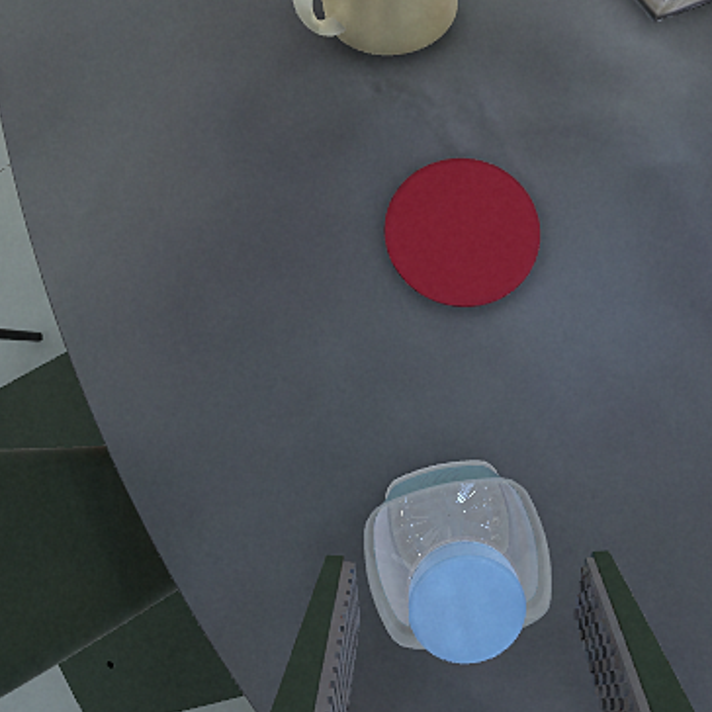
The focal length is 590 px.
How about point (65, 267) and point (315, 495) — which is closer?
point (315, 495)

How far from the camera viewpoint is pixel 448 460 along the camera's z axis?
12.19 inches

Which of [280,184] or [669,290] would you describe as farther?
[280,184]

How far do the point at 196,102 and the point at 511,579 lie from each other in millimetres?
343

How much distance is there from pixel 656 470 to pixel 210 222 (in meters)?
0.297

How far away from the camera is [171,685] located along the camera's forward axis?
726 millimetres

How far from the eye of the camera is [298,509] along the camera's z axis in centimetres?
31.7

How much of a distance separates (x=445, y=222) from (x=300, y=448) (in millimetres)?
149

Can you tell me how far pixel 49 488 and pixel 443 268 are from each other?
0.307 meters

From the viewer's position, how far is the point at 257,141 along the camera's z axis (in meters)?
0.345

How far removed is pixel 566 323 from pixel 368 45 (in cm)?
20.8

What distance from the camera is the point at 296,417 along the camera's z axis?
323mm

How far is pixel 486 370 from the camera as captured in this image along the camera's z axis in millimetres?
312

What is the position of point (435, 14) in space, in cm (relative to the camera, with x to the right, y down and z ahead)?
(4.3, -20.4, 30.8)

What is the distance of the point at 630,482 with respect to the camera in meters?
0.295

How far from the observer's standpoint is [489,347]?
0.314 m

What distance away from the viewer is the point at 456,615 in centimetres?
14.0

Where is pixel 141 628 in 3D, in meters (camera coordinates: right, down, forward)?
(-0.311, 0.384, 0.740)

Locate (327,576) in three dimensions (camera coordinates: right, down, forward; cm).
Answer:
(-0.8, 5.4, 13.9)

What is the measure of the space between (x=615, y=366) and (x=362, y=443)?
5.74 inches
